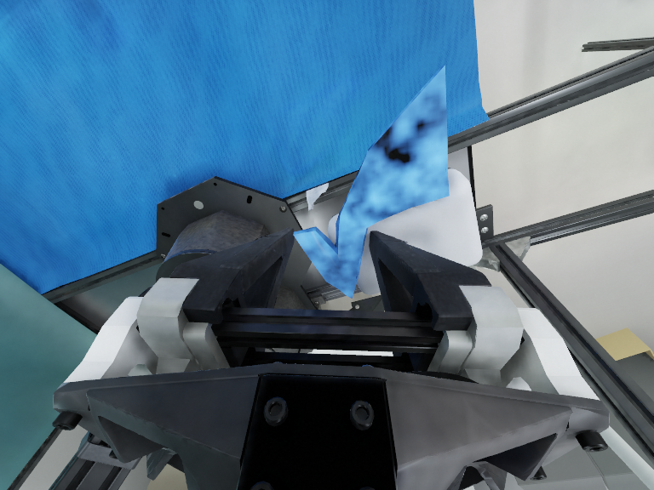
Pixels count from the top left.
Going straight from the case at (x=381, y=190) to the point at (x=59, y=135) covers 0.374 m.
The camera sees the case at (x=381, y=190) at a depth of 0.140 m.
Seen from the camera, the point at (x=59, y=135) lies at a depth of 0.283 m.
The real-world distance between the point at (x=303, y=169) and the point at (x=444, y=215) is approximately 0.188 m.
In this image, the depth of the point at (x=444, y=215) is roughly 0.151 m.
